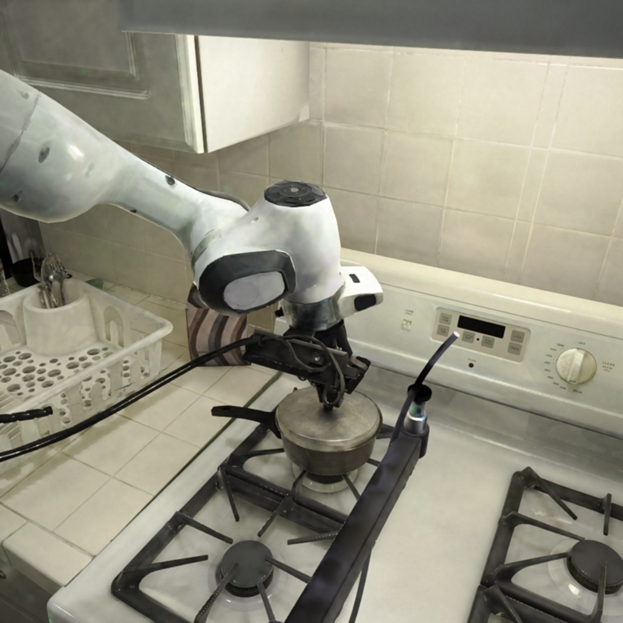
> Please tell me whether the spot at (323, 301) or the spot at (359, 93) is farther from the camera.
spot at (359, 93)
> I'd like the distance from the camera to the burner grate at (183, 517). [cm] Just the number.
75.4
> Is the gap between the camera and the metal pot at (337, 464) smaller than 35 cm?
no
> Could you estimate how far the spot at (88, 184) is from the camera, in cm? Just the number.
51.9
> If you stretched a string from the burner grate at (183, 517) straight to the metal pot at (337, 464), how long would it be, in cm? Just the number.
22.4
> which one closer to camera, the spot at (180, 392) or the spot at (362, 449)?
spot at (362, 449)
